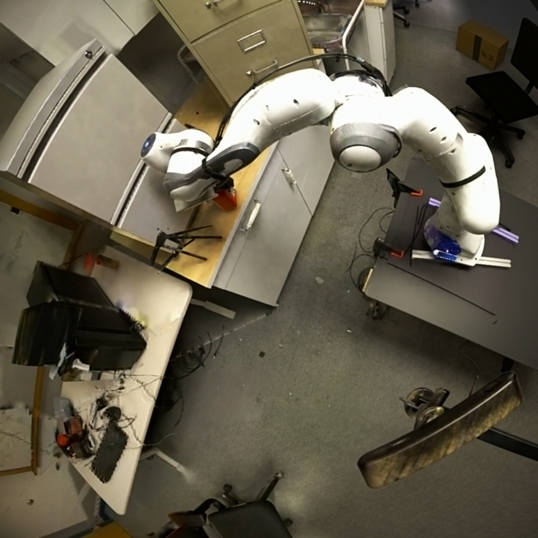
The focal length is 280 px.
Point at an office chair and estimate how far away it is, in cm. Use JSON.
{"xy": [255, 522], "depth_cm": 102.7}
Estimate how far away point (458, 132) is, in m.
0.37
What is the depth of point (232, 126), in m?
0.46
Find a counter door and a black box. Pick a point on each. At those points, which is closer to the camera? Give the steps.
Counter door: pixel (282, 202), depth ≈ 128.0 cm
Black box: pixel (45, 342), depth ≈ 74.1 cm
Depths: 74.1 < 128.0
Answer: black box
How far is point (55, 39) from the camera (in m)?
0.57
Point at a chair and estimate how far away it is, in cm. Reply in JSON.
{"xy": [508, 103], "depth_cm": 106.2}
